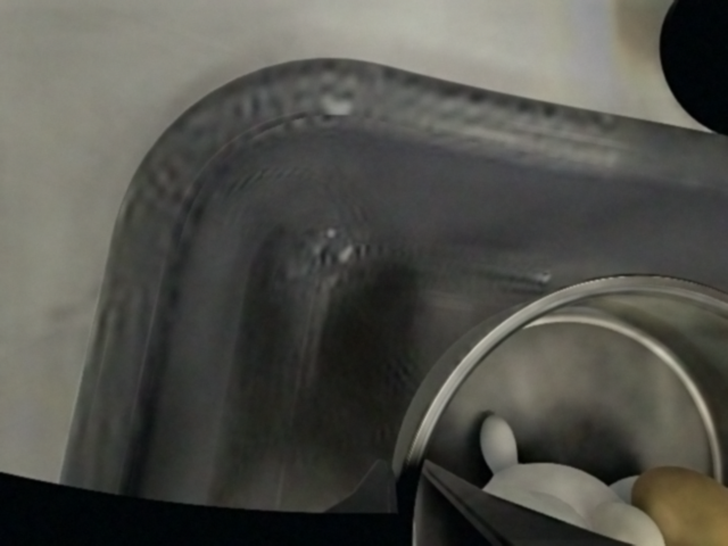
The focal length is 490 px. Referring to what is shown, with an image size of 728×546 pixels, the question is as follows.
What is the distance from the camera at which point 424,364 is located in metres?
0.159

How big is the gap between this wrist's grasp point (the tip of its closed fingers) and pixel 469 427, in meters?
0.023

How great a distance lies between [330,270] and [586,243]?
76mm

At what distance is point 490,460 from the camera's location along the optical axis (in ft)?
0.367

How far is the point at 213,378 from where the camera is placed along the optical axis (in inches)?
4.62

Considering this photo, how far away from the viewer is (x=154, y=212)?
84mm

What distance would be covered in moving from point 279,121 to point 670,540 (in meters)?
0.104

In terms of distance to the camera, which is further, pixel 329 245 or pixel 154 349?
pixel 329 245

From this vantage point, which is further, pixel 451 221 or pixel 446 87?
pixel 451 221

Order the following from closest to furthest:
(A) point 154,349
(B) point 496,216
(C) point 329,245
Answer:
(A) point 154,349, (B) point 496,216, (C) point 329,245

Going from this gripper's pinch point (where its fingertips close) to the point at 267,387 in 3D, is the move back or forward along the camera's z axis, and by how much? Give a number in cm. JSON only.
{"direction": "forward", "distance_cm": 3.9}

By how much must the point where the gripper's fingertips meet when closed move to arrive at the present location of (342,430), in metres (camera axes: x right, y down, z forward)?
(-0.014, 0.004, 0.045)

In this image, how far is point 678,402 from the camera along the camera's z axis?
127 millimetres

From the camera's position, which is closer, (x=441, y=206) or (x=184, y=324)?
(x=184, y=324)

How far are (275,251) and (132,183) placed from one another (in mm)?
63

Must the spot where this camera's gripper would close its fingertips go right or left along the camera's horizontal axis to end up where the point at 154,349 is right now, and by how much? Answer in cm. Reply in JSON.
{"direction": "left", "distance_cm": 4.3}

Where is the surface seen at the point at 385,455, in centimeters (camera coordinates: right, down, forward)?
(0.7, 5.7, 15.5)

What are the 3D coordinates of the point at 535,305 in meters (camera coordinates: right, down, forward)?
(0.033, 0.006, 0.094)

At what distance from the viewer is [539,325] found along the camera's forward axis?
4.90 inches

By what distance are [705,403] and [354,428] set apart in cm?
9.6

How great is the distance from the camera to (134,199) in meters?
0.084

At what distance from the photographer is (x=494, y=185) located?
11.0 cm

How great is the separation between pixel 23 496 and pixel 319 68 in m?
0.087

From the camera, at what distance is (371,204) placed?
132 mm

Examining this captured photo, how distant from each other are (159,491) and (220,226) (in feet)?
0.171

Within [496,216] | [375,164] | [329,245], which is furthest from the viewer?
[329,245]

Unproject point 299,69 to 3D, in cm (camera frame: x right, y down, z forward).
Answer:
(-1.2, -3.7, 9.0)
